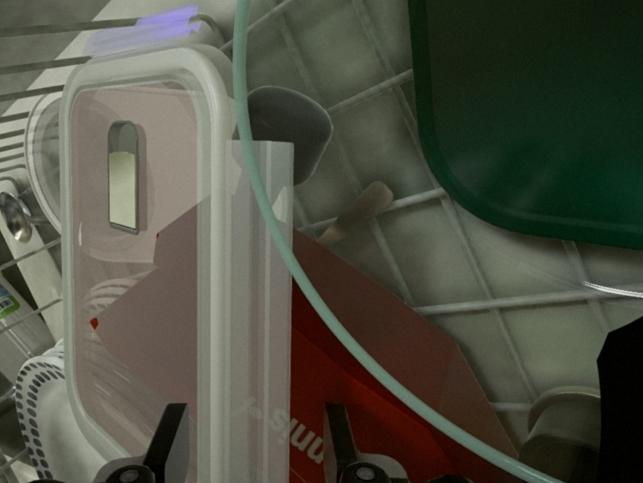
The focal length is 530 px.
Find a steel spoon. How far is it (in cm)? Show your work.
Location: (13, 211)
Edges: (4, 191), (32, 230)
Size in the image = √((32 − 4)² + (230 − 191)²) = 48 px
Physical size ≈ 3.9 cm
Depth = focal length × physical size / size in the image = 530 × 3.9 / 48 = 43.1 cm
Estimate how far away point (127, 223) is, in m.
0.21
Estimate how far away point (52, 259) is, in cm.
43.7
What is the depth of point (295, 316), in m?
0.18
